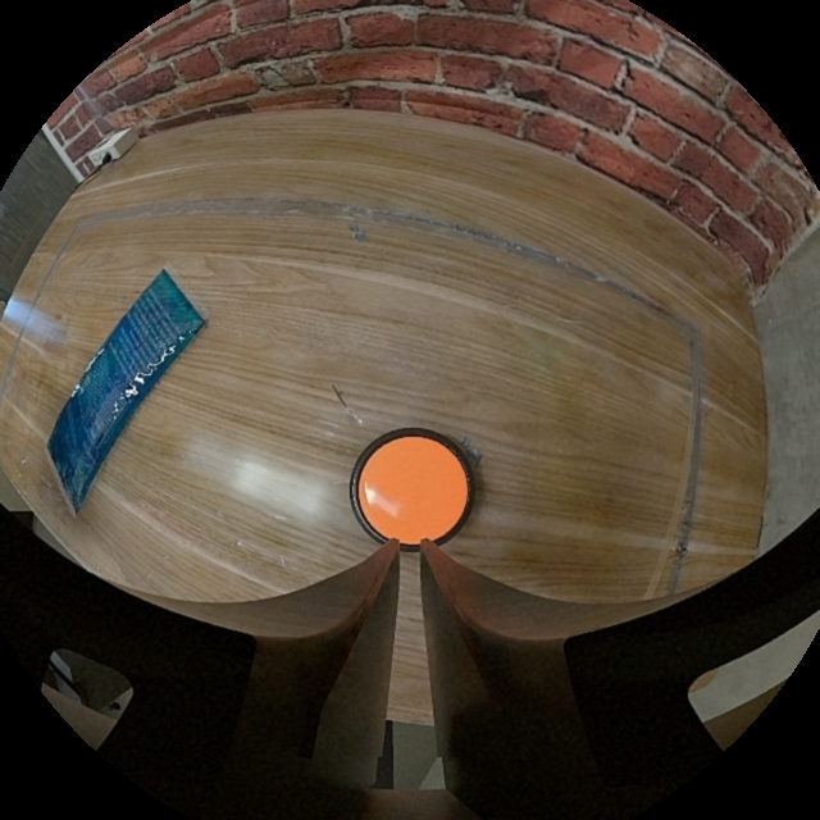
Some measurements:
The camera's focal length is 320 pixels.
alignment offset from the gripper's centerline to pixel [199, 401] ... left 19cm and down 2cm
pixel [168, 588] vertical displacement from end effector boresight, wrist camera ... down 16cm
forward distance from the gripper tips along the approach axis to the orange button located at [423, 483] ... 9cm
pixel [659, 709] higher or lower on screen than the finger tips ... lower
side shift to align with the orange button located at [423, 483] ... right 1cm
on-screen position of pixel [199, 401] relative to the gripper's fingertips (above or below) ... above
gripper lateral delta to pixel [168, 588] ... left 23cm
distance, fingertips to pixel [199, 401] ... 24cm
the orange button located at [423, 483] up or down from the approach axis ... down
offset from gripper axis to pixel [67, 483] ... left 40cm and down 8cm
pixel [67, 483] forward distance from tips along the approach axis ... 7cm
